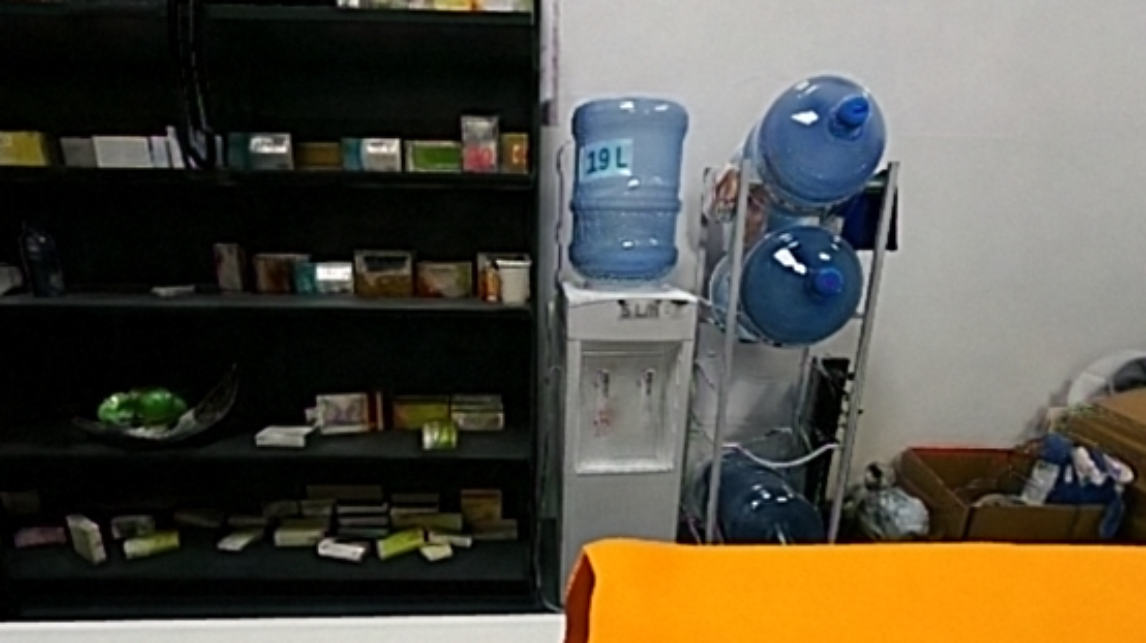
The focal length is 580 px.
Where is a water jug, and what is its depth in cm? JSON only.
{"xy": [789, 282], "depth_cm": 131.8}
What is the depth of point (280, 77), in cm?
155.7
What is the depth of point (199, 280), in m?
1.716
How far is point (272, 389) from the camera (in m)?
1.825
